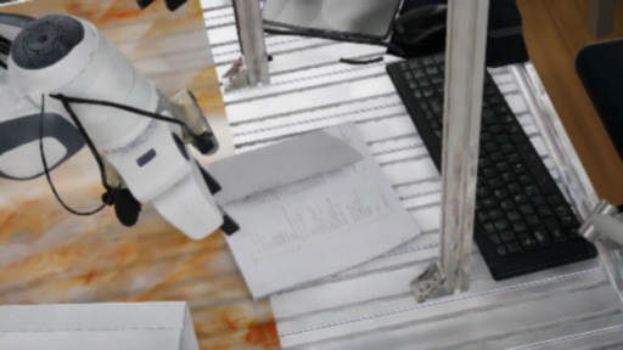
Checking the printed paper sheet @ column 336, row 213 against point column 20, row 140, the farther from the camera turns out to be the printed paper sheet @ column 336, row 213.
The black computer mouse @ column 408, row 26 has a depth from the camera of 1.60 metres.
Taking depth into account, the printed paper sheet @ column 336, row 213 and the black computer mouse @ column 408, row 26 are 0.32 metres apart.
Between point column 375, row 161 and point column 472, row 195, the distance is 0.27 metres.
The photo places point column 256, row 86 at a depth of 1.58 metres.
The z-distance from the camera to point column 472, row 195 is 1.21 metres.
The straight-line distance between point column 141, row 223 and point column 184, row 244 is 0.07 metres.
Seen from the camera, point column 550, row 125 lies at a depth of 1.49 metres.
